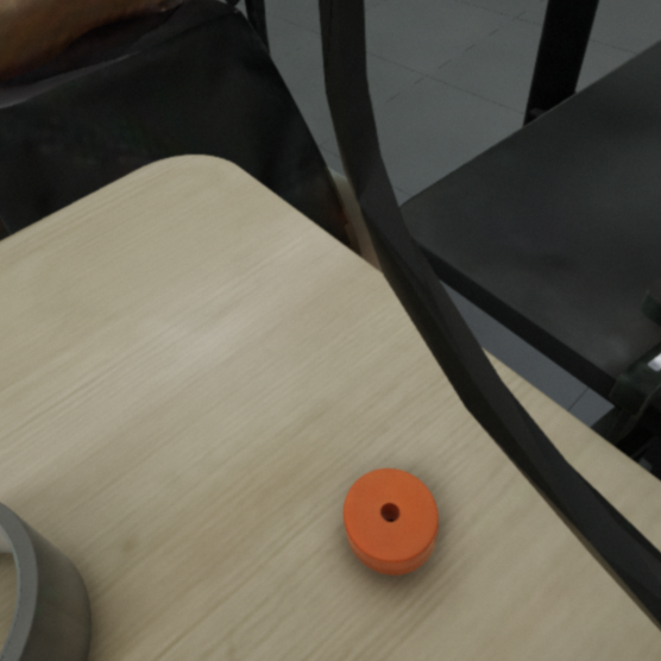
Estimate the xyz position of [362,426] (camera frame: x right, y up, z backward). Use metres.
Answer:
(0.014, -0.044, -0.278)

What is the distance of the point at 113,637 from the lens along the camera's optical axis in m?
0.230

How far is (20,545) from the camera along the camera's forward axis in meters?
0.203

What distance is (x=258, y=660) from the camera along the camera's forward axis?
0.730ft

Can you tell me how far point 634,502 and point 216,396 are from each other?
0.614 feet

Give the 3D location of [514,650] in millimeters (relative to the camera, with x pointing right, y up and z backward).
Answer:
(65, -113, -220)

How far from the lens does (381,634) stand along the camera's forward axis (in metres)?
0.226

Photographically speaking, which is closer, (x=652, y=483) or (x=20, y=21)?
(x=652, y=483)

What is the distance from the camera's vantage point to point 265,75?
0.662m

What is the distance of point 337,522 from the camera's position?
25.2cm

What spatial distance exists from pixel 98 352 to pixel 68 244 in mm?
97

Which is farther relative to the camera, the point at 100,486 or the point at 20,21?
the point at 20,21

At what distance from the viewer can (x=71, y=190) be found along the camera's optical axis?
57.3 cm

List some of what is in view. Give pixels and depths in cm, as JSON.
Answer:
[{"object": "orange circle", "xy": [411, 542], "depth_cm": 22.4}]

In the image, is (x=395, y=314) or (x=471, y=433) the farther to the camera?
(x=395, y=314)

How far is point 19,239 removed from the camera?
0.377 meters

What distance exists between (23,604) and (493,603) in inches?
6.49

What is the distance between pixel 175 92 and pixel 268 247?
366 mm
